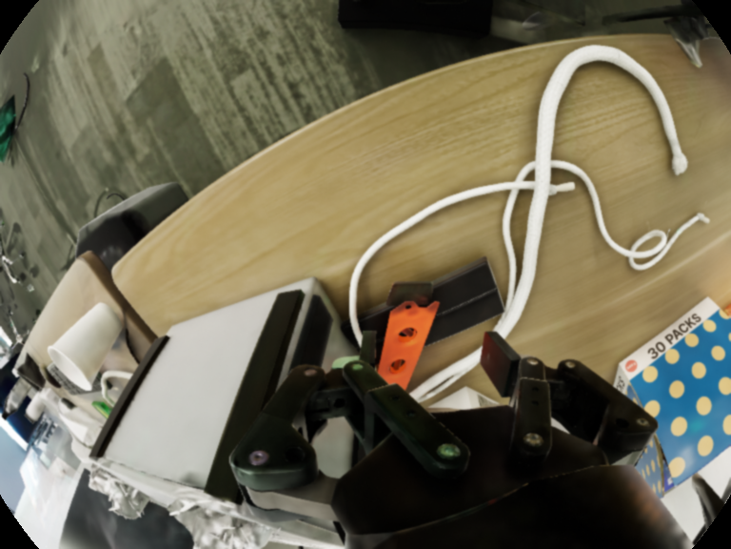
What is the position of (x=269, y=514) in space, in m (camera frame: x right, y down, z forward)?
(-0.028, 0.070, 0.062)

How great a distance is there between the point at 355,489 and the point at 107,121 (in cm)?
142.8

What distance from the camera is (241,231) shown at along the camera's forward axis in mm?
246

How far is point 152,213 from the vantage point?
2.493 ft

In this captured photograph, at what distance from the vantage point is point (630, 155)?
0.18 meters

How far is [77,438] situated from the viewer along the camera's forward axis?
0.56 m

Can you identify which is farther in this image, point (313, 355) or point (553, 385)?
point (313, 355)

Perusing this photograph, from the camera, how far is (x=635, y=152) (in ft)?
0.58

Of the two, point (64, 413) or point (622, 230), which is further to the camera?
point (64, 413)

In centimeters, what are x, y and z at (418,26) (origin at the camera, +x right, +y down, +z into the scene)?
(14.2, -66.7, 58.5)

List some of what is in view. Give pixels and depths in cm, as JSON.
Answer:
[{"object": "thin white cord", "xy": [501, 186], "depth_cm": 20.0}, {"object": "white cup", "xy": [91, 337], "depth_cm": 26.6}, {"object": "white rope", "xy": [543, 169], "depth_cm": 18.0}]

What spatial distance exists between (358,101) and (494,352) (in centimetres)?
18.6

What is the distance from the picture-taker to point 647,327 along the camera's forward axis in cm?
29.3

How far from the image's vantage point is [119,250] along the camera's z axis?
71.9 cm

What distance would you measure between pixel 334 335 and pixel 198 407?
136mm

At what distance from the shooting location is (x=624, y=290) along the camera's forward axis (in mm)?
260

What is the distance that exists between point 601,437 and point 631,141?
0.27m

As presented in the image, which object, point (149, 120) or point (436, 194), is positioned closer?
point (436, 194)
